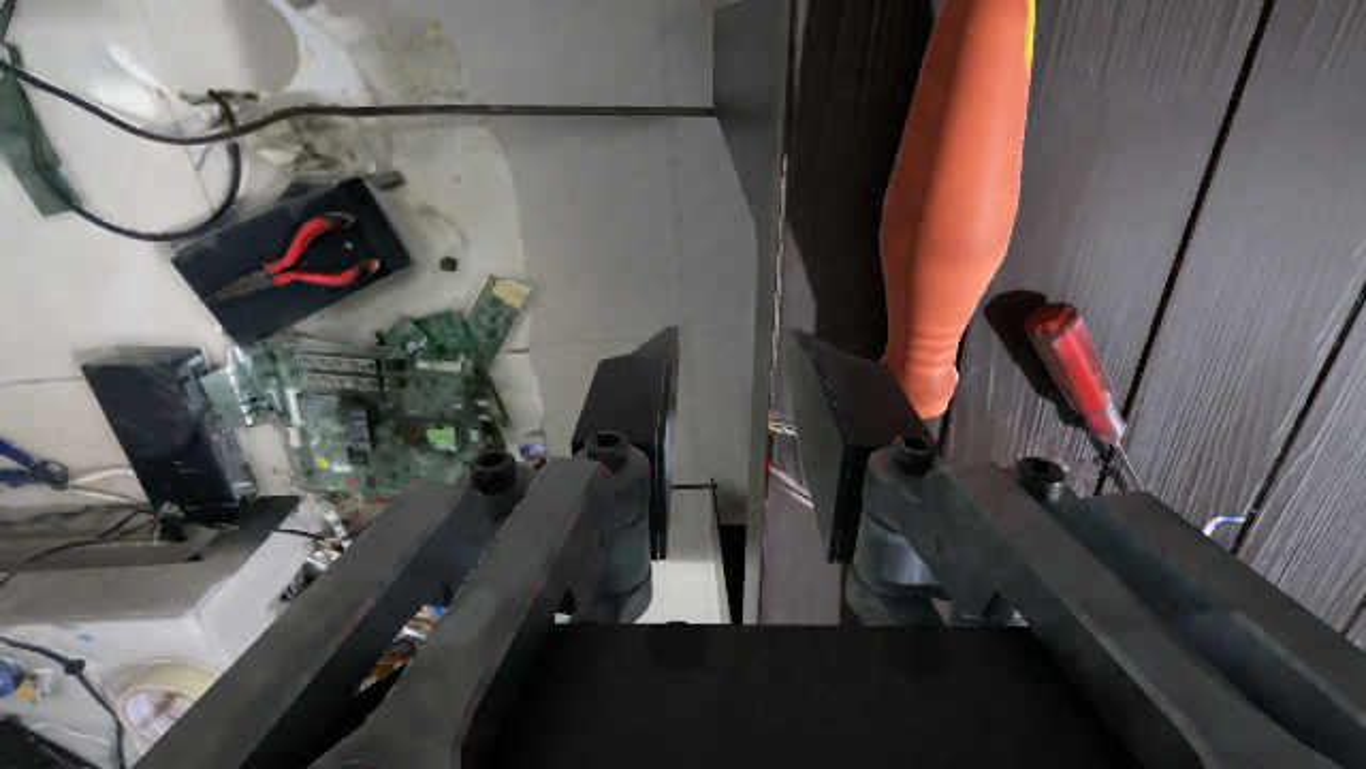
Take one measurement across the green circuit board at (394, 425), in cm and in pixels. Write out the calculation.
True span ≈ 20.8 cm
Edges: (273, 408), (483, 439)
Apparent span = √((483 − 273)² + (439 − 408)²) = 212 px
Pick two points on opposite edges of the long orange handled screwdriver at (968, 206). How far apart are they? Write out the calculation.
True span ≈ 3.0 cm
Edges: (887, 186), (1013, 218)
Apparent span = √((1013 − 887)² + (218 − 186)²) = 130 px
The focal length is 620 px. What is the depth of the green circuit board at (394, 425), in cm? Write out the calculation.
Distance = focal length × true span / apparent span = 620 × 20.8 / 212 = 60.8 cm
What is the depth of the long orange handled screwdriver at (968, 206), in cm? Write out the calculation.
Distance = focal length × true span / apparent span = 620 × 3.0 / 130 = 14.3 cm
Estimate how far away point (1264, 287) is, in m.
0.179
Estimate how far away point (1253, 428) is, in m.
0.200
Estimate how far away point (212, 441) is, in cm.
60.7
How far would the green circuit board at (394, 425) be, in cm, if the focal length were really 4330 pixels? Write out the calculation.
Distance = focal length × true span / apparent span = 4330 × 20.8 / 212 = 424.8 cm
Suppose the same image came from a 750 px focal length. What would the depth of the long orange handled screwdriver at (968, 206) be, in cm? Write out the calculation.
Distance = focal length × true span / apparent span = 750 × 3.0 / 130 = 17.3 cm
